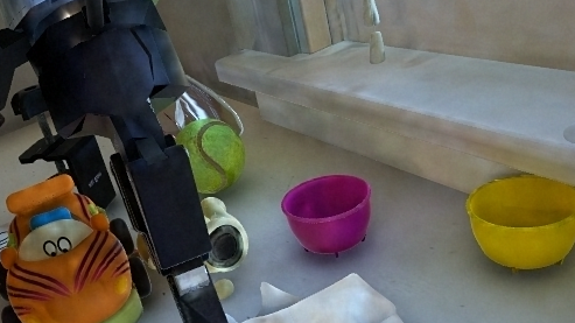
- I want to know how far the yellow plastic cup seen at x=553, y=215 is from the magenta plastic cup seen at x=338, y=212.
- 5.3 in
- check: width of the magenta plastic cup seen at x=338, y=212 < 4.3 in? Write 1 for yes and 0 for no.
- 1
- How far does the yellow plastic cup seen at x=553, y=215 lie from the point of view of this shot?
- 14.9 in
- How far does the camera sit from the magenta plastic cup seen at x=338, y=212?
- 17.9 in
